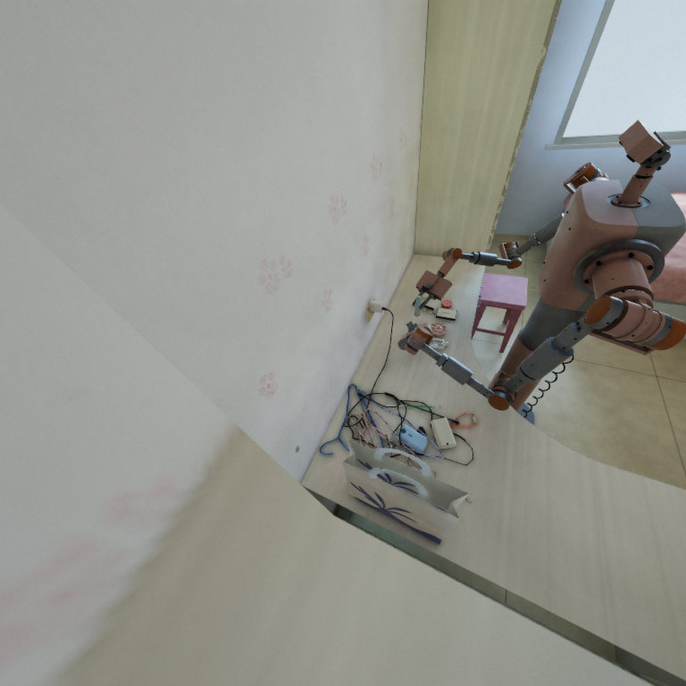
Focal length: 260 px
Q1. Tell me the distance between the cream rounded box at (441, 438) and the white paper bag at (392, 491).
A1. 40.2 cm or so.

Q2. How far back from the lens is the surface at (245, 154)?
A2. Approximately 44.6 cm.

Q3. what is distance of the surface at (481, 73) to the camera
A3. Roughly 110.1 cm from the viewpoint.

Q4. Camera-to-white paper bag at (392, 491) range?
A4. 65.4 cm from the camera.

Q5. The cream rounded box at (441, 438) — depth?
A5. 97.6 cm, roughly.

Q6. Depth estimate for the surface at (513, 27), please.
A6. Roughly 98.6 cm from the viewpoint.

